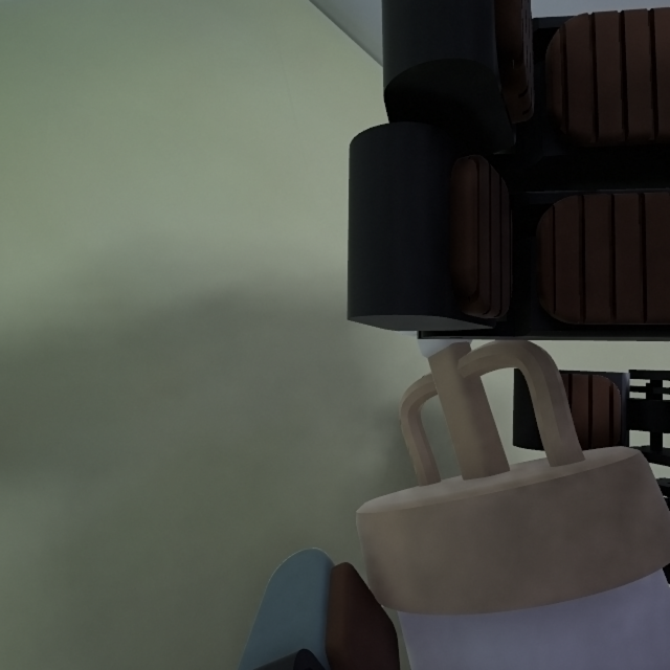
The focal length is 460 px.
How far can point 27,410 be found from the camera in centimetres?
13.5

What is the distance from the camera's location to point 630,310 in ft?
0.200

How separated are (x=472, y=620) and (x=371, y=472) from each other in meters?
0.088

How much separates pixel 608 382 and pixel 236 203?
14.9 cm

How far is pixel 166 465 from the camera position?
0.455 feet

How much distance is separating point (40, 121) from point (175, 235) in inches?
2.84

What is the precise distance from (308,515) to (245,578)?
0.025 meters

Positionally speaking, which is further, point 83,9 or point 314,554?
point 83,9

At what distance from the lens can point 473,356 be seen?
0.292 ft

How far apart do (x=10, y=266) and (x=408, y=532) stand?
0.153 metres

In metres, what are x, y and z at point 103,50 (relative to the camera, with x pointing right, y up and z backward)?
(-0.105, 0.128, -0.208)

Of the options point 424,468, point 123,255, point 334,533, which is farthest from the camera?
point 123,255

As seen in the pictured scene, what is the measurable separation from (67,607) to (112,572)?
0.012 m

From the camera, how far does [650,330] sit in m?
0.063

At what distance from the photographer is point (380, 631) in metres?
0.076

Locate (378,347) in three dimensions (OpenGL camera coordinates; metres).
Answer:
(0.017, -0.005, -0.178)

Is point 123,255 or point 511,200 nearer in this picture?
point 511,200

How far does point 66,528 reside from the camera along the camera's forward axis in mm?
125

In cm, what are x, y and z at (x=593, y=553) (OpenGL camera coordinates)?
(3.5, -3.0, -6.2)

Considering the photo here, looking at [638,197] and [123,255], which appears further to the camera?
[123,255]

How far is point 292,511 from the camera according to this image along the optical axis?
0.468 ft

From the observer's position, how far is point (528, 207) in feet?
0.221

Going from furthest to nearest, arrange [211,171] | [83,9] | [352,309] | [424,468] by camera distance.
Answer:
[83,9]
[211,171]
[424,468]
[352,309]
